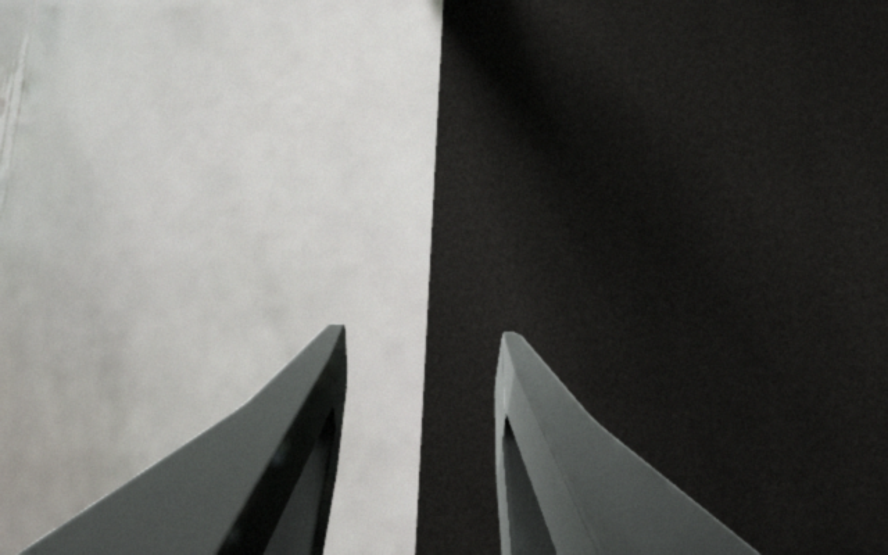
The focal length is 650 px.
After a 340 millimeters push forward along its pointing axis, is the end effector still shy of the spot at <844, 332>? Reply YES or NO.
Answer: NO
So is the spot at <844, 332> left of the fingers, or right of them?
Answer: Right
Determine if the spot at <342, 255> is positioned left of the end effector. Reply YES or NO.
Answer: YES
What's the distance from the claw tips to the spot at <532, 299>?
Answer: 374 millimeters
